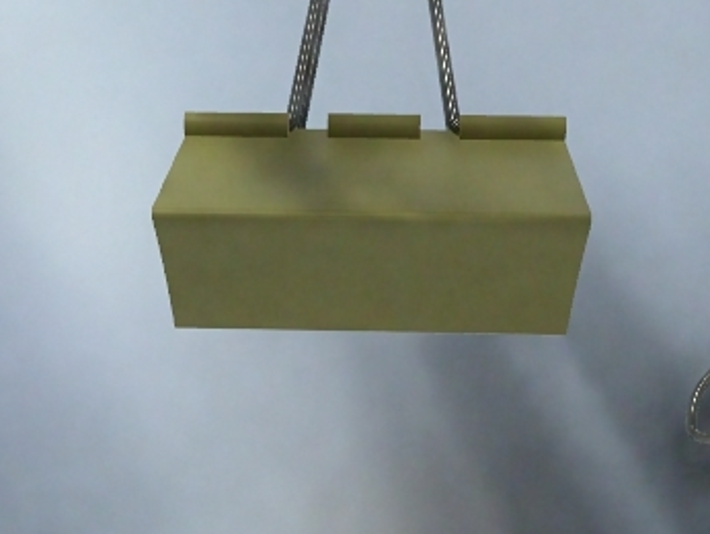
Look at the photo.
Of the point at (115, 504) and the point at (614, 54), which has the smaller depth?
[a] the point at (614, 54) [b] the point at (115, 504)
[b] the point at (115, 504)
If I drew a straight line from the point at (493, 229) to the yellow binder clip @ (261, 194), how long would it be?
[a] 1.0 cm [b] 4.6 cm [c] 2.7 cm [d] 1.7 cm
[c] 2.7 cm
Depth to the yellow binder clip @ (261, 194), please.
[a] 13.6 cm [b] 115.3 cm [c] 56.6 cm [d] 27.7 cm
[a] 13.6 cm
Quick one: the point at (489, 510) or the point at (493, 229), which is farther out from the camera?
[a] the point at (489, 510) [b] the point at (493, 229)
[a] the point at (489, 510)
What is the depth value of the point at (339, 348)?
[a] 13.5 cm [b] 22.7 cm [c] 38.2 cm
[b] 22.7 cm
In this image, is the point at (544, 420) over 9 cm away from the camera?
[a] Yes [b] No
[a] Yes
